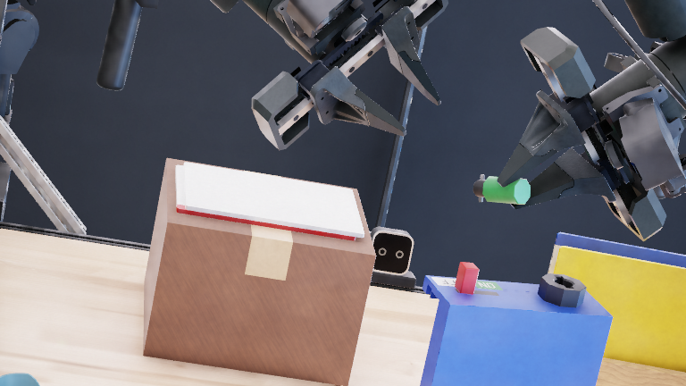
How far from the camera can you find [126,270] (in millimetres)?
2036

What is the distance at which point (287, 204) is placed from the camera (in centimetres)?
189.2

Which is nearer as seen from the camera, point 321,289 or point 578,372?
point 578,372

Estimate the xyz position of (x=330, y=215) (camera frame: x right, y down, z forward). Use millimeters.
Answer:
(-12, 20, 1885)

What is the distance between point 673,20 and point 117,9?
903 millimetres

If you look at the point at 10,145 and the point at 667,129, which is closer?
the point at 667,129

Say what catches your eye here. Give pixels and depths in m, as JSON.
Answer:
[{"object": "green cylinder", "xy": [493, 193], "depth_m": 1.638}, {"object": "white rectangular panel", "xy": [213, 197], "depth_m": 1.867}, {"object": "carton", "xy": [280, 308], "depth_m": 1.839}]

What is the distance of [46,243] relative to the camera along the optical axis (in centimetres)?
206.3

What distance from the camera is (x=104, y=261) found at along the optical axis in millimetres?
2047

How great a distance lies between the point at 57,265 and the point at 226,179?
0.669 feet

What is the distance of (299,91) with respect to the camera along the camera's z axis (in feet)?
5.486

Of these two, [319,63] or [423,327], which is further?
[423,327]

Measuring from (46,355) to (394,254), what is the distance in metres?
0.454

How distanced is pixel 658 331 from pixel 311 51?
50.3cm

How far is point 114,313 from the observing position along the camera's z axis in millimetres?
1926

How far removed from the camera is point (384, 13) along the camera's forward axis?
169.1 centimetres

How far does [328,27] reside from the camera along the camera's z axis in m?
1.666

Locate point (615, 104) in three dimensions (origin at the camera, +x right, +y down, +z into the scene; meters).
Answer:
(0.209, -0.067, 1.606)
